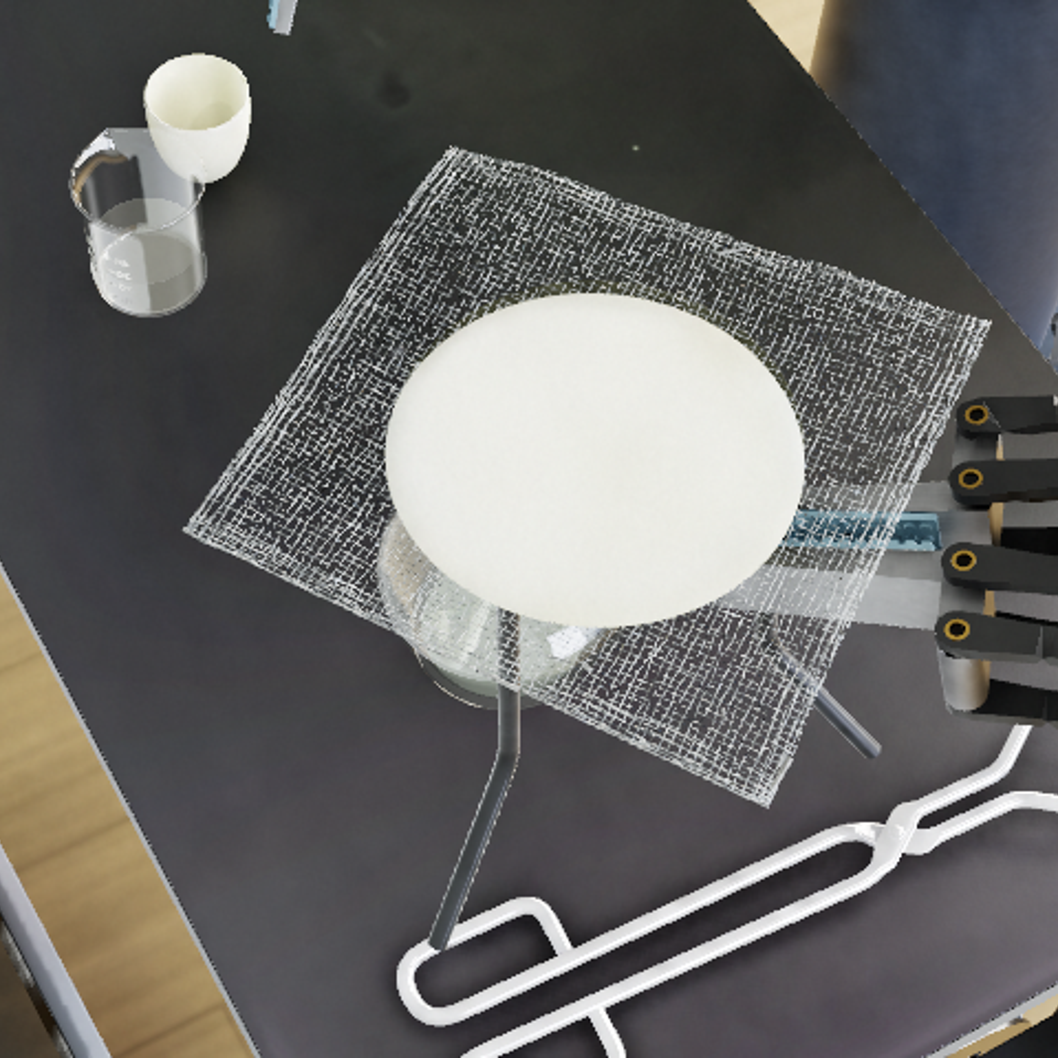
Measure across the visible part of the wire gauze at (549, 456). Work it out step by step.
Actual size ~ 10.2 cm
Endpoints: (386, 449), (804, 469)
Size in pixels = sqrt((804 - 386)**2 + (469 - 449)**2) = 418 px
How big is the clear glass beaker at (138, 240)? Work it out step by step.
Actual size ~ 7.5 cm
Endpoints: (138, 128), (138, 317)
Size in pixels = 317 - 128 = 189 px
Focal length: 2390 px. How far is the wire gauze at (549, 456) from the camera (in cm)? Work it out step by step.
Depth = focal length * actual size / size in pixels = 2390 * 10.2 / 418 = 58.3 cm
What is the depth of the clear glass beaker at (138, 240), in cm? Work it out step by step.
Depth = focal length * actual size / size in pixels = 2390 * 7.5 / 189 = 94.8 cm
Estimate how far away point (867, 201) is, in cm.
99.5
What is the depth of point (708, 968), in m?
0.816
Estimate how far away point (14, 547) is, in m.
0.898
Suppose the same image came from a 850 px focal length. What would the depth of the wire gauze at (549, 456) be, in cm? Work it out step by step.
Depth = focal length * actual size / size in pixels = 850 * 10.2 / 418 = 20.7 cm
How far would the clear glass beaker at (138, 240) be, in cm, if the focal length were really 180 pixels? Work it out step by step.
Depth = focal length * actual size / size in pixels = 180 * 7.5 / 189 = 7.1 cm
